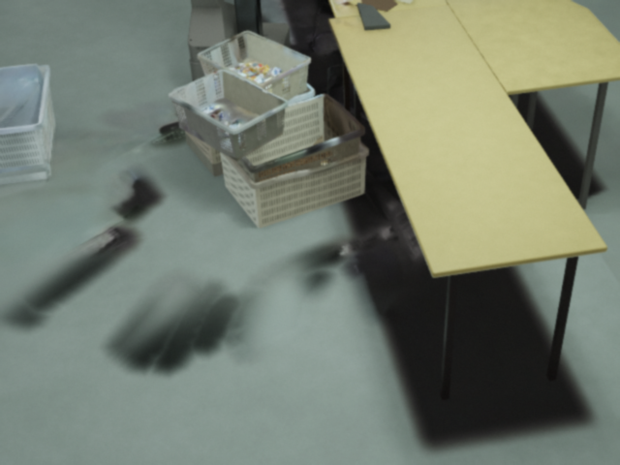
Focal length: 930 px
**Question:** Say whether the white basket at (256,100) is located less than 30 ft from the camera that shot this. Write 1 for yes and 0 for no.
**Answer:** 1

**Question:** Straight-line distance, the spot at (11,85) to the white basket at (256,100)?
**Answer:** The distance from the spot at (11,85) to the white basket at (256,100) is 4.4 ft.

**Question:** Between the spot at (20,69) and the spot at (225,128), which is further from where the shot was taken?
**Answer:** From the camera's viewpoint, the farther of the spot at (225,128) and the spot at (20,69) is the spot at (20,69).

**Question:** What depth would a depth sensor at the camera report for the spot at (9,75)?
**Answer:** In this image, the depth of the spot at (9,75) is roughly 15.8 ft.

**Question:** Estimate depth: the spot at (307,87).
**Answer:** Relative to the camera, the spot at (307,87) sits at a depth of 15.3 ft.

**Question:** How far into the scene is the spot at (344,137), counting from the camera?
**Answer:** Judging by eye, the spot at (344,137) is 14.0 ft from the camera.

